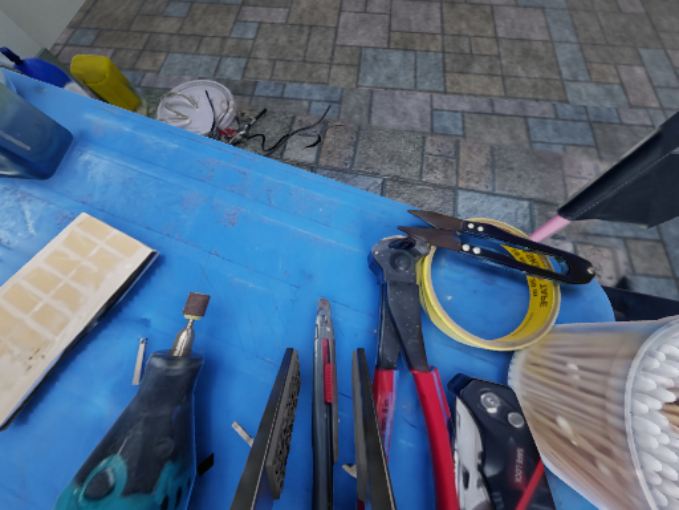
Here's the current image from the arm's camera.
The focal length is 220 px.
[request] So is the white bucket lid near [199, 118] further from the camera than 20 inches, would you say?
1: No
2: Yes
[reply] 2: Yes
[request] Is the spot at pixel [15, 303] in front of the spot at pixel [564, 409], as seen from the camera?
1: No
2: Yes
[reply] 1: No
[request] Which of the spot at pixel [406, 363] or the spot at pixel [317, 11] is the shorter distance from the camera?
1: the spot at pixel [317, 11]
2: the spot at pixel [406, 363]
[reply] 2: the spot at pixel [406, 363]
[request] Along the viewing direction, how far away is the spot at pixel [28, 506]?
1: 2.8 inches
2: 4.9 inches
[reply] 2: 4.9 inches
[request] I want to know how far the spot at pixel [219, 364] is from the camera.
1: 3.4 inches
2: 5.8 inches
[reply] 2: 5.8 inches
[request] distance camera the spot at pixel [574, 86]
1: 24.5 inches
2: 35.3 inches
[reply] 2: 35.3 inches
